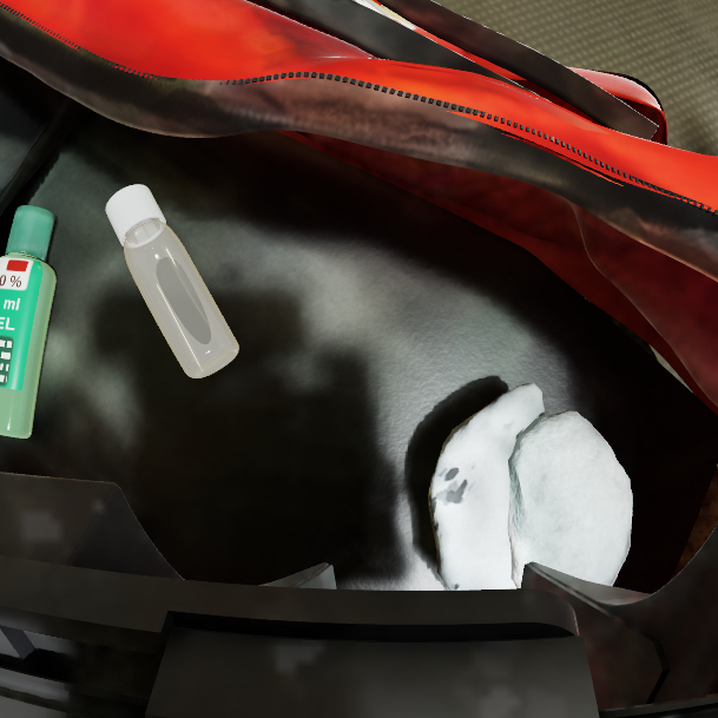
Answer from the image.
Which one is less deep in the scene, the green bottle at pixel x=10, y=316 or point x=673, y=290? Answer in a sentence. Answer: Of the green bottle at pixel x=10, y=316 and point x=673, y=290, the shallower in depth is point x=673, y=290.
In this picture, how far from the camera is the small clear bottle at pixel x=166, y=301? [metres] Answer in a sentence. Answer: In this image, the depth of the small clear bottle at pixel x=166, y=301 is roughly 0.27 metres.
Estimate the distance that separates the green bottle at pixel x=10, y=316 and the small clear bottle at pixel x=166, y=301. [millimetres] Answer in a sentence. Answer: The distance from the green bottle at pixel x=10, y=316 to the small clear bottle at pixel x=166, y=301 is 87 millimetres.
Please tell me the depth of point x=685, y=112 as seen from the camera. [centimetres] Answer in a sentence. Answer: Seen from the camera, point x=685, y=112 lies at a depth of 127 centimetres.
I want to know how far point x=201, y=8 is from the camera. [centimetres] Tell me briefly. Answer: The distance from the camera to point x=201, y=8 is 14 centimetres.
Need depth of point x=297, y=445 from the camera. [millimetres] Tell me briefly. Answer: The z-distance from the camera to point x=297, y=445 is 288 millimetres.
